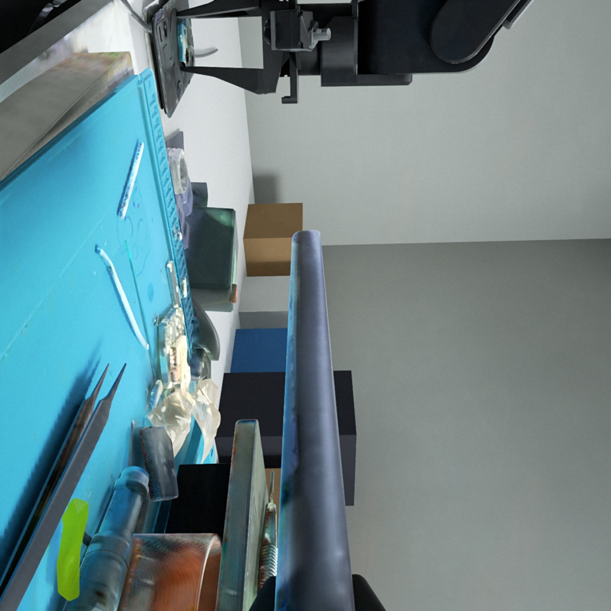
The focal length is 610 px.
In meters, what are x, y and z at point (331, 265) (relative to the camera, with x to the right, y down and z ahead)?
(0.054, -0.083, 1.265)

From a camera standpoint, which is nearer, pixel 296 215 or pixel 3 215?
pixel 3 215

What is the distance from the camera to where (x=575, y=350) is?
1047mm

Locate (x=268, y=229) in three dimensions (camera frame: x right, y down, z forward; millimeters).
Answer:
(-64, -131, 1052)

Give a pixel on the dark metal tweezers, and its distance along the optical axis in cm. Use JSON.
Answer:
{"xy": [39, 518], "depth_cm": 19.0}

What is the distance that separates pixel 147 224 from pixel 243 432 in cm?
12.2

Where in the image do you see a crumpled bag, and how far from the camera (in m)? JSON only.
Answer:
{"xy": [203, 398], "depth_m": 0.377}

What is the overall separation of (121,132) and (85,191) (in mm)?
57

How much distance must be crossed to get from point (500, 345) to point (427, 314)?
0.143 metres

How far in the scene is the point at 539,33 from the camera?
105.1 centimetres

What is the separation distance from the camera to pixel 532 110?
1.137 m

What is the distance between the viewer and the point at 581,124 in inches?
45.44

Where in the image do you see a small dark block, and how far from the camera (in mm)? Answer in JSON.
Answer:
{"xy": [165, 481], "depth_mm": 293}

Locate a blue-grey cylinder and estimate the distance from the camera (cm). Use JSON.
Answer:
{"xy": [103, 559], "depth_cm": 22.4}

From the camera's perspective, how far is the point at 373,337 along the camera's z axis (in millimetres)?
1089

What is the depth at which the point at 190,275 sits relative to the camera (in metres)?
0.451

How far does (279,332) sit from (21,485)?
724 mm

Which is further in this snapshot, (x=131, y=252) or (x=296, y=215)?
(x=296, y=215)

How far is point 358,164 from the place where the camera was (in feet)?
3.956

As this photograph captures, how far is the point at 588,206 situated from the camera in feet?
4.152
